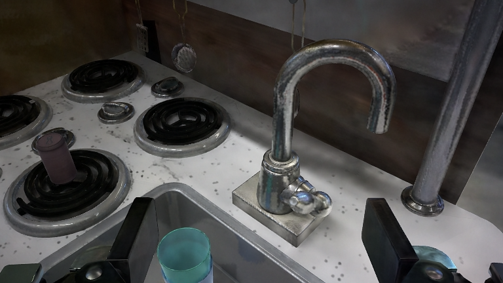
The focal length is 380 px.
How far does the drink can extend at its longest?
I'd put the drink can at 5.7 centimetres.

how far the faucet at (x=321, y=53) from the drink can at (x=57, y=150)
Looks like 28.3 centimetres.

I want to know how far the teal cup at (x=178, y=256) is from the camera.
Maybe 38.0 centimetres.

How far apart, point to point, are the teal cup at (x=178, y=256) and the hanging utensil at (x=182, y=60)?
Approximately 28.3 centimetres.

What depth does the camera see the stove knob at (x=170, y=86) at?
About 60.7 centimetres.

